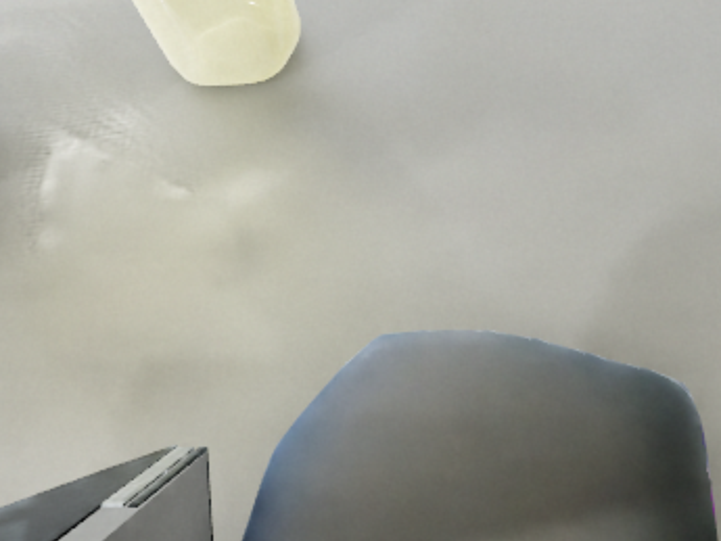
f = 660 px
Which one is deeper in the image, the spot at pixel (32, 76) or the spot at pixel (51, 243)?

the spot at pixel (32, 76)

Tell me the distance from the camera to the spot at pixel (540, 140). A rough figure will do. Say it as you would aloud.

twenty-one centimetres

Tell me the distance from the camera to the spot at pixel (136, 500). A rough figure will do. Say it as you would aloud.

nine centimetres

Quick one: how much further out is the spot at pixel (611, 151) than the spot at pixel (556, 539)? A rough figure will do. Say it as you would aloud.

eleven centimetres

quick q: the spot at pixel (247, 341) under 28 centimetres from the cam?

yes

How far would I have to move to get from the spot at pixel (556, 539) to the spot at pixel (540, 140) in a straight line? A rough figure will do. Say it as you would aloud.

fourteen centimetres

